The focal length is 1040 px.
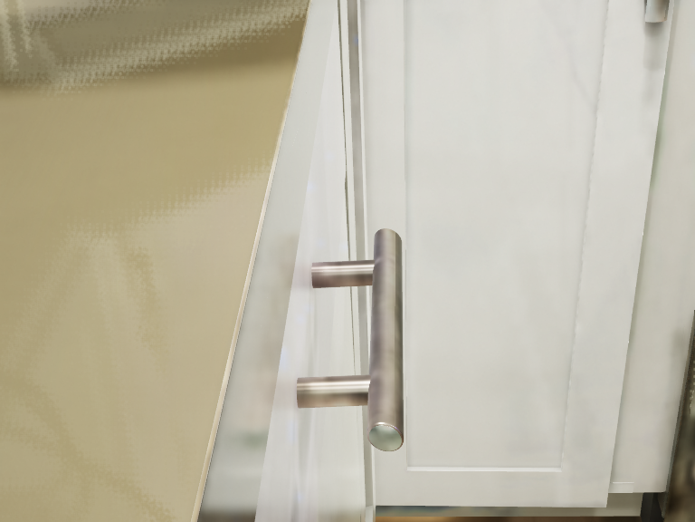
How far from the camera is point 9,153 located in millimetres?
244

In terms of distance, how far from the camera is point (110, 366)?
0.17 meters

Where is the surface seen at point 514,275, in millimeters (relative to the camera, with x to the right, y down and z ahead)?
(172, 14, 1073)

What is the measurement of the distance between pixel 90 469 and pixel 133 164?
3.99 inches

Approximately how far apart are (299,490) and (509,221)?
0.72m

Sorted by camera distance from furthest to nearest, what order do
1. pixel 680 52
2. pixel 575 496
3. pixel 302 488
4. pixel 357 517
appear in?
pixel 575 496, pixel 680 52, pixel 357 517, pixel 302 488

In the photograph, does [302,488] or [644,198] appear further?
[644,198]

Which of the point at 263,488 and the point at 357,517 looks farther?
the point at 357,517

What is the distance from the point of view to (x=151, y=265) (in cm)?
19.8

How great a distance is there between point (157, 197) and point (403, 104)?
2.520 feet

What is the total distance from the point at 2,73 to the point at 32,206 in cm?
8.5

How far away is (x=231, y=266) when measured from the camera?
7.72 inches

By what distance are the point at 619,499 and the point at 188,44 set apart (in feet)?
3.90

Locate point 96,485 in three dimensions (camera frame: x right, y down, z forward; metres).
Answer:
(-0.036, 0.032, 0.147)

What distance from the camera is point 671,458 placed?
1.22 m

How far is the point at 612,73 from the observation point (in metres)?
0.95

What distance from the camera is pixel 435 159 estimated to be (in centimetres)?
100.7

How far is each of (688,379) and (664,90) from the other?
0.34 metres

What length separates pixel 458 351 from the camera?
3.702 ft

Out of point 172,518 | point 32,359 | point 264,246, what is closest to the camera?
point 172,518

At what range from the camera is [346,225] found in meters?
0.70

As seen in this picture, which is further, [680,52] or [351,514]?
[680,52]

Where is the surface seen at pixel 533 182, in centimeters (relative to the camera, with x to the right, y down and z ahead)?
(18.1, -7.6, 101.5)
